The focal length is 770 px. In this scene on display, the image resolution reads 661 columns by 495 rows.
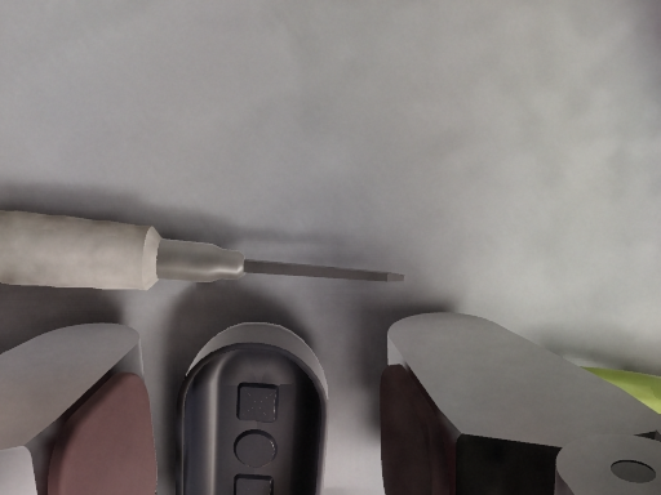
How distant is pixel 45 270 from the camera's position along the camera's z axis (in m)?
0.132

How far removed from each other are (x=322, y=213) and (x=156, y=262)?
3.1cm

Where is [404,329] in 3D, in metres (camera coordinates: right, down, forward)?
(0.013, 0.015, 0.139)

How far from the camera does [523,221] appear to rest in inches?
5.60

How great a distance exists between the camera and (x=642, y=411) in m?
0.106

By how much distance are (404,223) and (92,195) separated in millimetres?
58

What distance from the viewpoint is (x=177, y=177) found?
0.460 feet

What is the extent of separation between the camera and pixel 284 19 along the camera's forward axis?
13.1cm

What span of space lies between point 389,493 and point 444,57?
0.252 feet

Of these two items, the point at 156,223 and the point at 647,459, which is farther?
the point at 156,223

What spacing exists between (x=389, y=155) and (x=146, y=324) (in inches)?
2.26

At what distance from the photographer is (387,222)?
14.3 centimetres

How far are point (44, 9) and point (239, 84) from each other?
3.5 centimetres

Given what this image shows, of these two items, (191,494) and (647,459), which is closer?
(647,459)

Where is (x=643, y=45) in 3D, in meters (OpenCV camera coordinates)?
(0.054, -0.035, 0.132)

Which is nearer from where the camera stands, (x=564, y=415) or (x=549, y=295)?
(x=564, y=415)

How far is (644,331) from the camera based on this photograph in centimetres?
14.9

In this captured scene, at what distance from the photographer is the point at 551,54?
0.436ft

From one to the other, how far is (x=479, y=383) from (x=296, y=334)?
1.75 inches

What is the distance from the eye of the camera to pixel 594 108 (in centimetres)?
13.6

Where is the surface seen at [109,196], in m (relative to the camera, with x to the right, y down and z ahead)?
(-0.041, -0.009, 0.141)
